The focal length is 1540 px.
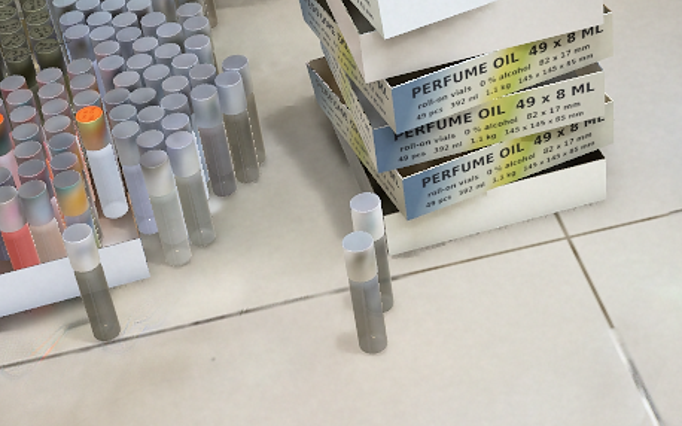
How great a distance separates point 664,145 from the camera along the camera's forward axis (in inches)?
40.24

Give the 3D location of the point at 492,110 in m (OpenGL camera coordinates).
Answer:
(0.090, 0.061, -0.920)

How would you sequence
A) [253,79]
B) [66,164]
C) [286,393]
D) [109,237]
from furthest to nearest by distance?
[253,79] > [109,237] > [66,164] > [286,393]

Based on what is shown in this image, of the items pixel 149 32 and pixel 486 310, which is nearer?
pixel 486 310

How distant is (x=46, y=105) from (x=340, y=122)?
192 millimetres

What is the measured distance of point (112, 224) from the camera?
1028mm

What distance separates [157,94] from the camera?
1.016m

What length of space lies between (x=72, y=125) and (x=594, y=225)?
339mm

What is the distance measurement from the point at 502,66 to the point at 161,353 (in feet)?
0.876

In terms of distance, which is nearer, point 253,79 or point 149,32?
point 149,32

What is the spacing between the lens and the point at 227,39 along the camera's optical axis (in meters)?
1.186

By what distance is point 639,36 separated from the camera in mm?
1121

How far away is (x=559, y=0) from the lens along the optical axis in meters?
0.883

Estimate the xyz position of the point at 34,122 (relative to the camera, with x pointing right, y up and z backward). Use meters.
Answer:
(-0.198, 0.058, -0.995)

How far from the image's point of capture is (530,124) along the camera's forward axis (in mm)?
933

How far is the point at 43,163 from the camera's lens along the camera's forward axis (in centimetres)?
95.1

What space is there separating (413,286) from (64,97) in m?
0.266

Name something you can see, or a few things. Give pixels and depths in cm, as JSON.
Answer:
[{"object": "capped vial", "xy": [161, 203], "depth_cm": 95.4}]
